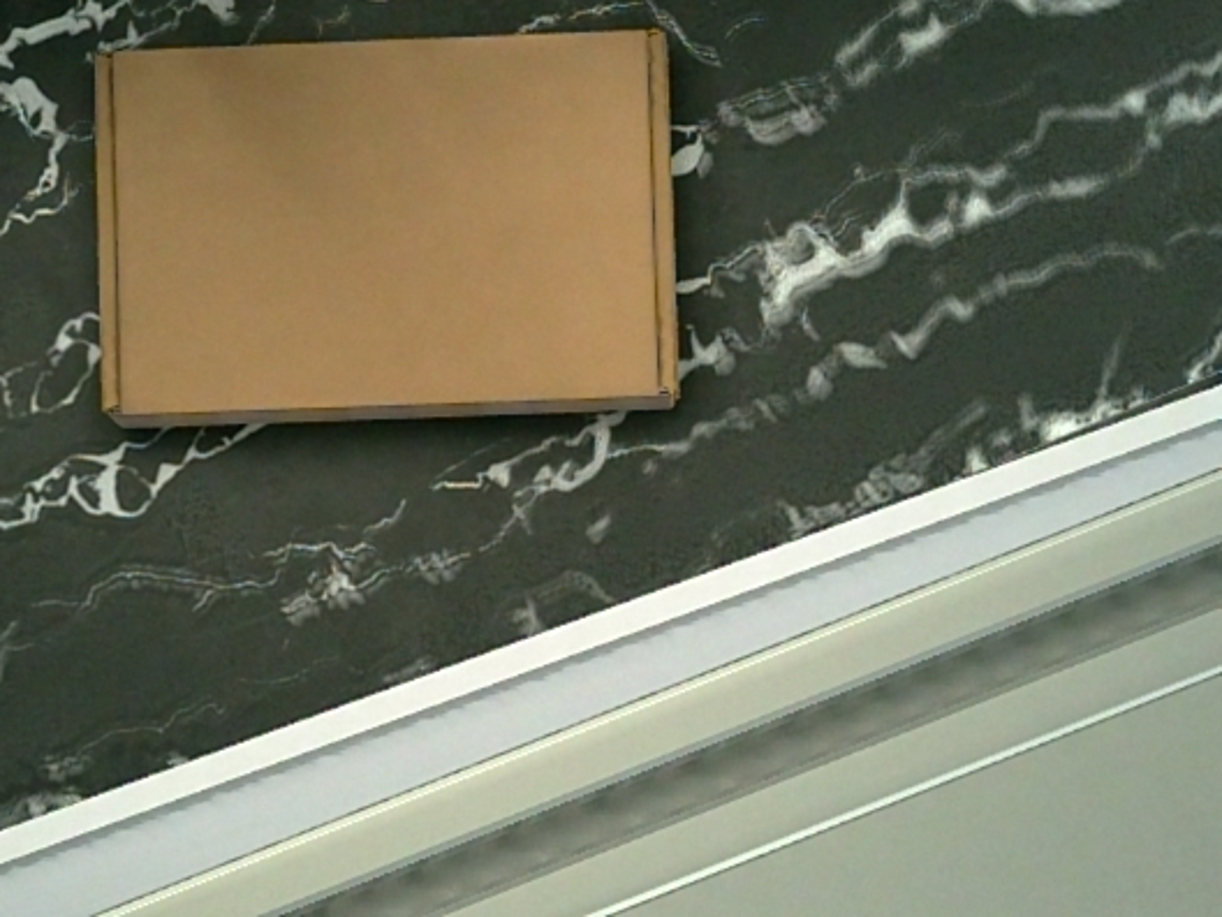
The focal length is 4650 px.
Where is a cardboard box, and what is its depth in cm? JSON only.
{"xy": [401, 216], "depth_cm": 166.4}
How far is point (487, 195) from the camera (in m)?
1.663
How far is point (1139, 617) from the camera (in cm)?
72.9
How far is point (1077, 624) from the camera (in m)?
0.729
